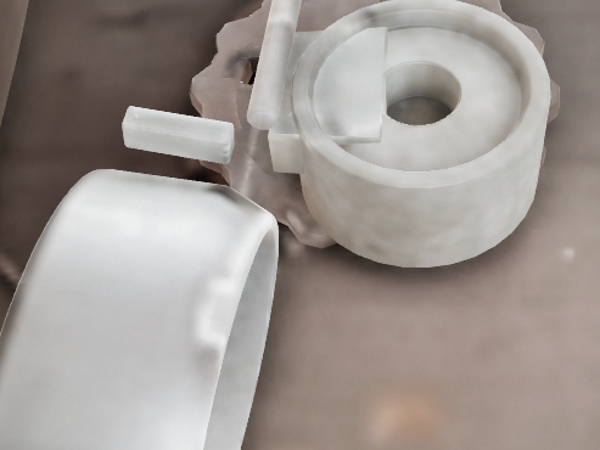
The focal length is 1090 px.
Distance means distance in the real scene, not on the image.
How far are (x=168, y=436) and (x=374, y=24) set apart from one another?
0.330ft

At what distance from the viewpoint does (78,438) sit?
16.5 centimetres

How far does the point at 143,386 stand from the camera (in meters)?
0.17

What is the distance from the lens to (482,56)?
0.22m

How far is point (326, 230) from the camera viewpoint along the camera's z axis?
0.22 meters

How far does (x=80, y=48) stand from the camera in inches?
10.73

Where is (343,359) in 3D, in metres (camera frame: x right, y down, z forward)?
(0.009, 0.027, 0.215)

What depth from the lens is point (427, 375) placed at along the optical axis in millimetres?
212

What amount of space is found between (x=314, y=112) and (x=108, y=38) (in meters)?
0.08

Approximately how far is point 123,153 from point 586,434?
119mm

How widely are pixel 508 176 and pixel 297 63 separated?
0.157ft

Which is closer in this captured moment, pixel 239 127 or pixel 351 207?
pixel 351 207

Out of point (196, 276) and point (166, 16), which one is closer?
point (196, 276)

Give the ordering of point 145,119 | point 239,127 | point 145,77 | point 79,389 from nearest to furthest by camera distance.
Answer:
1. point 79,389
2. point 145,119
3. point 239,127
4. point 145,77

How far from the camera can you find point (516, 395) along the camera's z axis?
0.21 meters

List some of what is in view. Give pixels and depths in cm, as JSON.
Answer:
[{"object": "short hollow silver cylinder", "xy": [164, 426], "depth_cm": 16.5}, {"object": "short off-white cylinder", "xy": [458, 125], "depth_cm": 20.7}]

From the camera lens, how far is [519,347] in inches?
8.41

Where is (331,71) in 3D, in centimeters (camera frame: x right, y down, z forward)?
(0.6, -3.1, 21.8)
